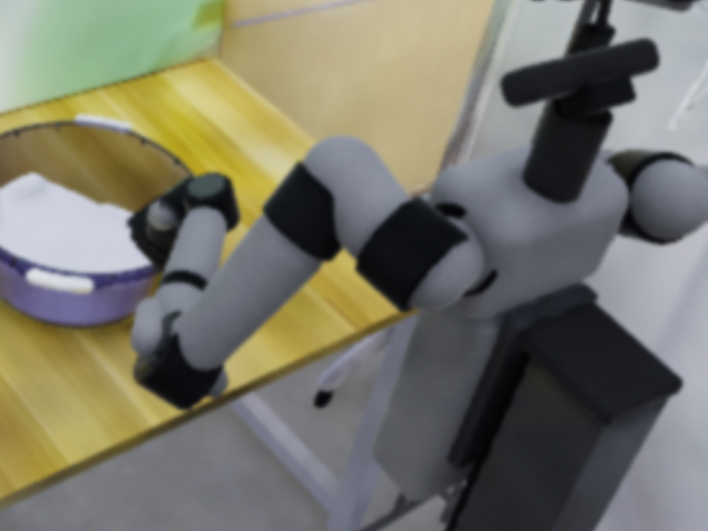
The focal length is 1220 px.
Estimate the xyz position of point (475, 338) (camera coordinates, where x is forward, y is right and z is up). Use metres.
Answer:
(1.259, 0.118, -0.072)

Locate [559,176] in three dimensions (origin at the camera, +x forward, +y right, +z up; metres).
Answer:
(1.193, 0.193, 0.086)

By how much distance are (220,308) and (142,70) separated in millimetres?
1218

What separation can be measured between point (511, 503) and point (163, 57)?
4.311 feet

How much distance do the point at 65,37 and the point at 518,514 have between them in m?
1.265

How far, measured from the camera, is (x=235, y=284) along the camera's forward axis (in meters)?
1.200

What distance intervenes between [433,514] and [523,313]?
1.466 meters

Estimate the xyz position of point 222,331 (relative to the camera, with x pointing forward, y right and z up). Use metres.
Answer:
(1.217, -0.131, -0.065)

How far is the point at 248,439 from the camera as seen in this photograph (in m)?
2.671

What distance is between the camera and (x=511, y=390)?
129.8 centimetres

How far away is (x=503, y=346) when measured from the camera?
1262mm

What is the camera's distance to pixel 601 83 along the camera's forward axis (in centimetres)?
113.6

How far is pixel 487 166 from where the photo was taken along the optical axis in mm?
1231

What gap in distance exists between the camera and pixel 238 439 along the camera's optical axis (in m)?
2.664

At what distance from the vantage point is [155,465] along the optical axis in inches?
100.64

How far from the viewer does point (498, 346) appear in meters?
1.268
